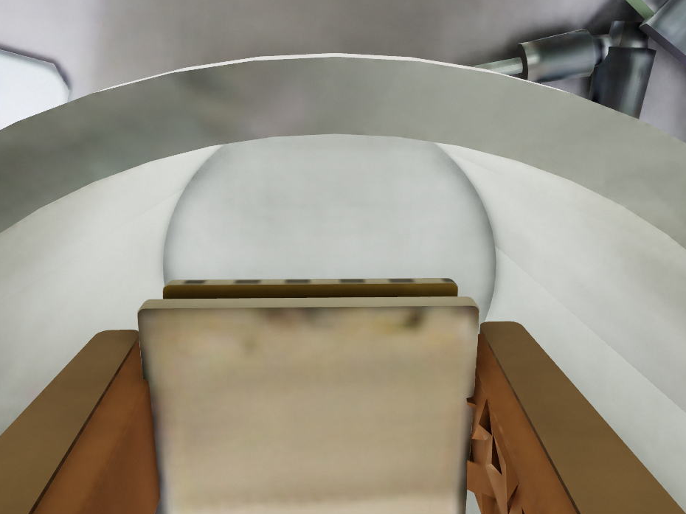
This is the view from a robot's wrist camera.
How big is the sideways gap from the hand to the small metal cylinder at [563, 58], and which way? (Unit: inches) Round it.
2 in right.
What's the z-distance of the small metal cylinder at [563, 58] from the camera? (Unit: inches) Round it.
About 5 in.
